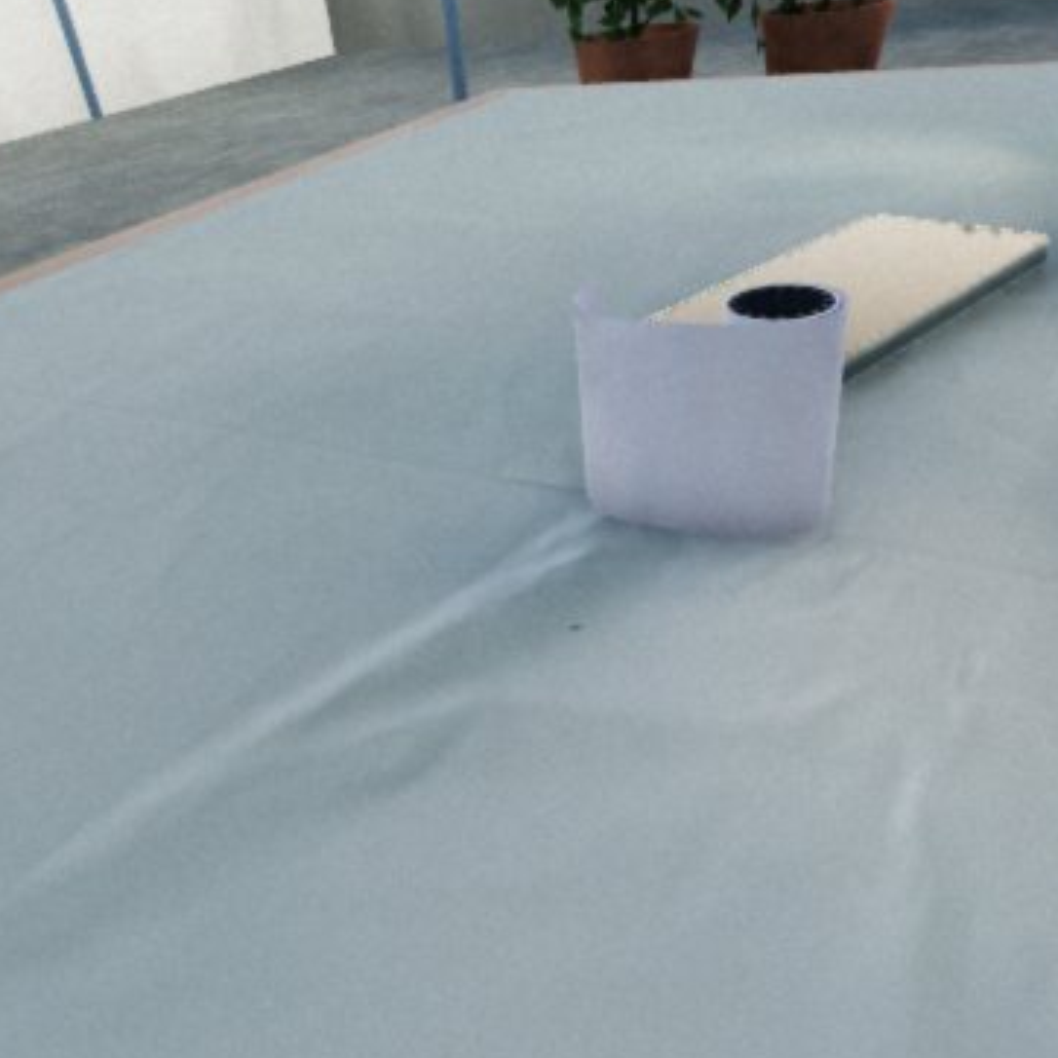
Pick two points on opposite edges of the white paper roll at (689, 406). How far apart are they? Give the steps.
Real span ≈ 6.3 cm
Edges: (581, 404), (838, 410)
Span in pixels = √((838 - 581)² + (410 - 404)²) = 257 px
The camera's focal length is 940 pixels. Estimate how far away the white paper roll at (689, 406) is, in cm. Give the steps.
Distance = focal length × real span / span in pixels = 940 × 6.3 / 257 = 23.0 cm
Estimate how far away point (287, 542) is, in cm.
26.7
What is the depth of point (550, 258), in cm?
45.6
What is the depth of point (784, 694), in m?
0.19
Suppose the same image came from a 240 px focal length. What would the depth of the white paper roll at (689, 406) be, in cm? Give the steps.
Distance = focal length × real span / span in pixels = 240 × 6.3 / 257 = 5.9 cm
